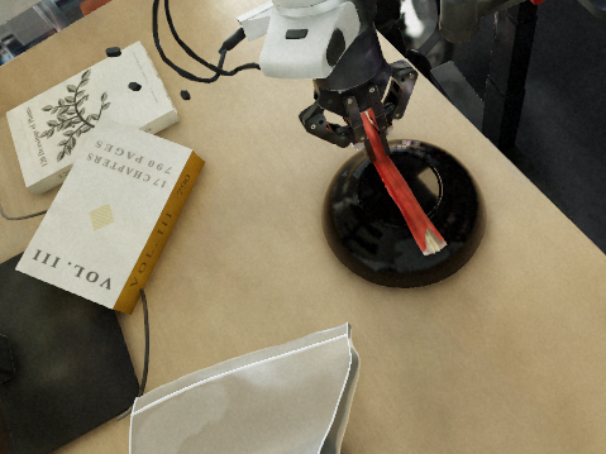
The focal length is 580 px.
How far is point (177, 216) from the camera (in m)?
0.78
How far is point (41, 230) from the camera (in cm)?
73.4
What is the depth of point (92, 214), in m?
0.74
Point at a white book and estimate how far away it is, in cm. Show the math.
Location: (108, 266)
Endpoints: (72, 293), (150, 134)
Size in pixels = sqrt((150 - 72)^2 + (293 - 134)^2) = 177 px
Actual size ≈ 22.5 cm
Depth = focal length * actual size / size in pixels = 580 * 22.5 / 177 = 73.7 cm
